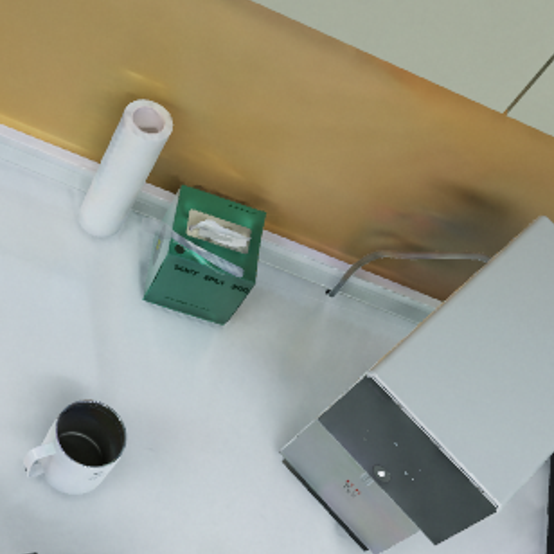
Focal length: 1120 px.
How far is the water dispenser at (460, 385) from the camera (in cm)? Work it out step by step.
Actual span ≈ 17.8 cm
Endpoints: (411, 331), (537, 469)
Apparent span = √((537 - 411)² + (469 - 331)²) = 187 px
Distance = focal length · actual span / apparent span = 1120 · 17.8 / 187 = 106.6 cm
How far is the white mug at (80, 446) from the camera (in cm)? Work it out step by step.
Actual span ≈ 11.7 cm
Endpoints: (50, 483), (113, 408)
Apparent span = √((113 - 50)² + (483 - 408)²) = 98 px
Distance = focal length · actual span / apparent span = 1120 · 11.7 / 98 = 133.7 cm
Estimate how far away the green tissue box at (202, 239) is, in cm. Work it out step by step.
Actual span ≈ 15.8 cm
Endpoints: (178, 312), (217, 196)
Apparent span = √((217 - 178)² + (312 - 196)²) = 122 px
Distance = focal length · actual span / apparent span = 1120 · 15.8 / 122 = 145.0 cm
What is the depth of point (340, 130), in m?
1.32
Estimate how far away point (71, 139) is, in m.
1.44
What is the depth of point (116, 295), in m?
1.44
